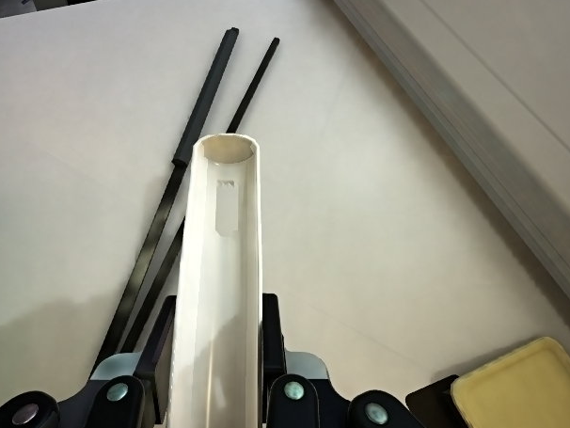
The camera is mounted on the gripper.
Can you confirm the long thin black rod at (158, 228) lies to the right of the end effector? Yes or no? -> no
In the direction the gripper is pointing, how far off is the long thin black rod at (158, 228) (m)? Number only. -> 0.103
